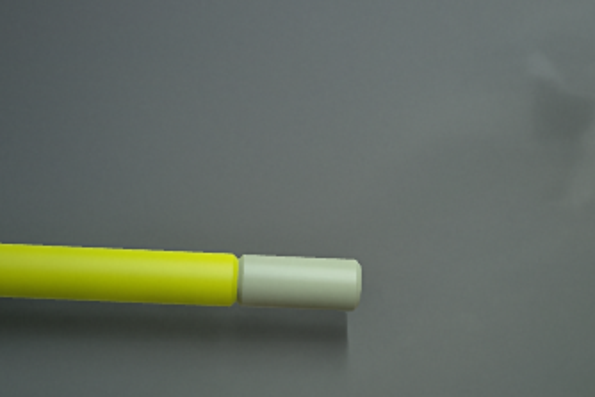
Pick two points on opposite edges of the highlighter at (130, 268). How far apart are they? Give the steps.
Actual size ≈ 1.5 cm
Edges: (129, 302), (132, 249)
Size in the image = sqrt((132 - 129)^2 + (302 - 249)^2) = 53 px
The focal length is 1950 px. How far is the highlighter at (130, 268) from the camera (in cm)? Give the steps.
Depth = focal length * actual size / size in the image = 1950 * 1.5 / 53 = 55.2 cm
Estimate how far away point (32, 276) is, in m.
0.541
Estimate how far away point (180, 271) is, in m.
0.546
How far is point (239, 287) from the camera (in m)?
0.548
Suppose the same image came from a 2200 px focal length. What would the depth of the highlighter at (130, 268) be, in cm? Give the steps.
Depth = focal length * actual size / size in the image = 2200 * 1.5 / 53 = 62.3 cm
